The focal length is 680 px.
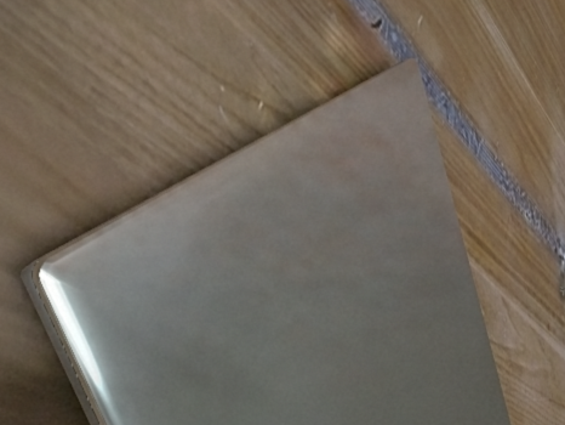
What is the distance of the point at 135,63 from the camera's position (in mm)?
238

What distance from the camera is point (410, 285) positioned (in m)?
0.330

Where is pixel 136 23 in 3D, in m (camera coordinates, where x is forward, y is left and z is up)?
(0.239, 0.051, 0.065)

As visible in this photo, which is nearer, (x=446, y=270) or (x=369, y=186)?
(x=369, y=186)

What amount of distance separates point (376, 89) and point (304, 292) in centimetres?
10.9

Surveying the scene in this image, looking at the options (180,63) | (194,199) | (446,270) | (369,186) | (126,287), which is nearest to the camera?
(126,287)

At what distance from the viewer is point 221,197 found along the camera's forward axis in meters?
0.237

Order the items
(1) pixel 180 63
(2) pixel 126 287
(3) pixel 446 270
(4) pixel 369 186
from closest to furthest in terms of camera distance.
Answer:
(2) pixel 126 287
(1) pixel 180 63
(4) pixel 369 186
(3) pixel 446 270

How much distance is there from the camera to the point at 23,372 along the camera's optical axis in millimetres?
201

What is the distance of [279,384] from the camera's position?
253mm

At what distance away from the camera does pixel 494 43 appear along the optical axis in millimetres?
480

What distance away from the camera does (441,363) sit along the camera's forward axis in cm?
34.9

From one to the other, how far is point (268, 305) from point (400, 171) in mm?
114

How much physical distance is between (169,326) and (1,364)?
0.158ft

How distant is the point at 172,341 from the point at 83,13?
109 millimetres

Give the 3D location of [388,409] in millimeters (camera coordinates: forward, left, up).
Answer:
(308, -48, -89)

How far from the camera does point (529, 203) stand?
1.682 ft

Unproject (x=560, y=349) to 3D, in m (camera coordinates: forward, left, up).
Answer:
(0.546, -0.227, -0.111)

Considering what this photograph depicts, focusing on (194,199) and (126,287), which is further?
(194,199)

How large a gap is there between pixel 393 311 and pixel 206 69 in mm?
140

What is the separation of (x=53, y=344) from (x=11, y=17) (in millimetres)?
96

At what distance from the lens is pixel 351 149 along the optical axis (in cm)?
29.8

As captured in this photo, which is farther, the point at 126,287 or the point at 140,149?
the point at 140,149
